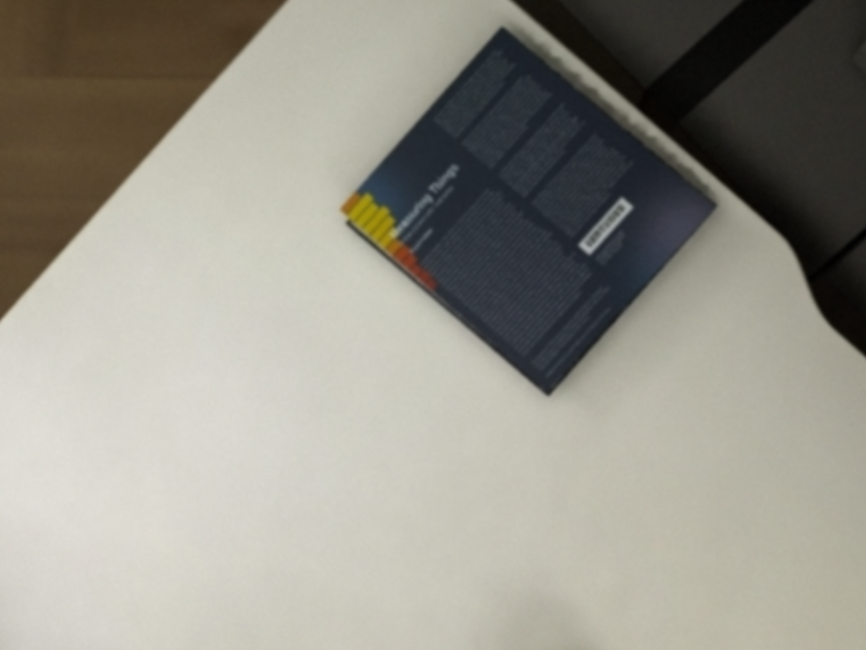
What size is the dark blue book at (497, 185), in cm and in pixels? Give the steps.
Real size ≈ 23.6 cm
Opposite edges: (420, 119), (633, 302)
Size in pixels = sqrt((633 - 420)^2 + (302 - 119)^2) = 281 px
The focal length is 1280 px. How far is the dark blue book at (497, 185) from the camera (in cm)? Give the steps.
Distance = focal length * real size / size in pixels = 1280 * 23.6 / 281 = 107.5 cm
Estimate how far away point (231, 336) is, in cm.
115.4
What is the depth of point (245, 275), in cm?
115.3
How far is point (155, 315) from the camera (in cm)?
116.5
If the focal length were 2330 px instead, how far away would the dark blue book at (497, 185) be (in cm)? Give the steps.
Distance = focal length * real size / size in pixels = 2330 * 23.6 / 281 = 195.7 cm
